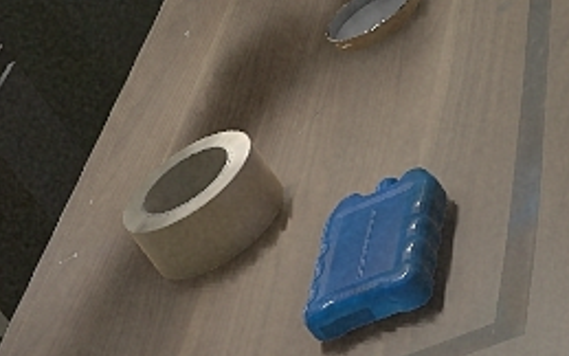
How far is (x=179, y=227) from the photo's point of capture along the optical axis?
126.4 cm

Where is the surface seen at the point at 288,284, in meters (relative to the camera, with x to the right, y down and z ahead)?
(0.003, 0.074, 1.200)

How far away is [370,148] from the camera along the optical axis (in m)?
1.298

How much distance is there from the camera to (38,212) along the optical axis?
1.939 metres

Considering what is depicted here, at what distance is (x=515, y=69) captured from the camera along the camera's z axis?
126.8 cm

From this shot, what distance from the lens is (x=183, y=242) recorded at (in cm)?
127.1

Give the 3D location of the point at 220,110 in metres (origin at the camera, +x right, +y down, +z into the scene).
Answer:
(-0.056, -0.059, 1.520)

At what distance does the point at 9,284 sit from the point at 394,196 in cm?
94.2

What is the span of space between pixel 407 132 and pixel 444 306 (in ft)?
0.800

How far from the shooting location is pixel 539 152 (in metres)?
1.152

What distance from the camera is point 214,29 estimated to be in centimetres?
169.5

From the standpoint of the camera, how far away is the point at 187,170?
1350 mm

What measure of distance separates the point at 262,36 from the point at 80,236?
0.273m

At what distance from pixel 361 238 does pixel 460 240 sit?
6.5cm

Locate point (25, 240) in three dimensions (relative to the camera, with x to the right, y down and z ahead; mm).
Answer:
(-297, 72, 1966)

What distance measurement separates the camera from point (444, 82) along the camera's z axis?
1316mm

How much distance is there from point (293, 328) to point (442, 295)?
119 mm
